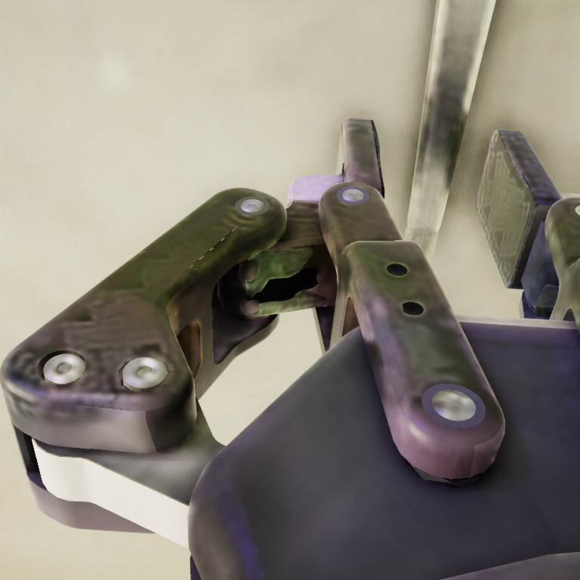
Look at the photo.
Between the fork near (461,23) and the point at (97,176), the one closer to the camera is the fork near (461,23).
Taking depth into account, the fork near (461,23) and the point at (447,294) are 8.0 centimeters apart.
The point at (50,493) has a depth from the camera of 9.0 centimeters.
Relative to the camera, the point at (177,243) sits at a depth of 10.6 centimeters.
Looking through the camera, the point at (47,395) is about 7.9 centimeters away.
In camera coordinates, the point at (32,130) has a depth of 17.2 centimeters.
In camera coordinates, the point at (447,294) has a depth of 19.8 centimeters.
